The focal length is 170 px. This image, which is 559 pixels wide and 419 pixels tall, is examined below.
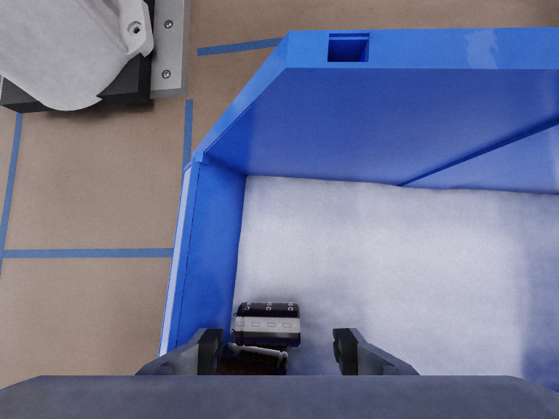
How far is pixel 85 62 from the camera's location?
168 millimetres

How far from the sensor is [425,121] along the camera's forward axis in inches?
2.73

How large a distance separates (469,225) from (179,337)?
0.772 feet

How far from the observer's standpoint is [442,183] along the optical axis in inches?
5.27

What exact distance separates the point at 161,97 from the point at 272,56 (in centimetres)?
23.0

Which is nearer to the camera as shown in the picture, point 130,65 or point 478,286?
point 478,286

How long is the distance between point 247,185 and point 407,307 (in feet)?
0.555

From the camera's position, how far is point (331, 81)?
2.16 inches

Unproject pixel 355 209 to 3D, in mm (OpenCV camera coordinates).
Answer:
(66, 0, 150)

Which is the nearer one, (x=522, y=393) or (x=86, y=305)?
(x=522, y=393)

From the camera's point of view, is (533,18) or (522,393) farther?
(533,18)

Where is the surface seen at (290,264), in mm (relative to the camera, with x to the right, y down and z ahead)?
(10, 48, 150)

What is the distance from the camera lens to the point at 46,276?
20.6 centimetres

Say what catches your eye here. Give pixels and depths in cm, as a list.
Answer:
- dark cylinder (284, 328): 11.9 cm
- blue bin (465, 100): 5.7 cm

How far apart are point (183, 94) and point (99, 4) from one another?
91 mm

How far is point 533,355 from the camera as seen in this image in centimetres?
13.0

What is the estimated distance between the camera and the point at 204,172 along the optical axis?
128 mm

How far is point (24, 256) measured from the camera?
21.1cm
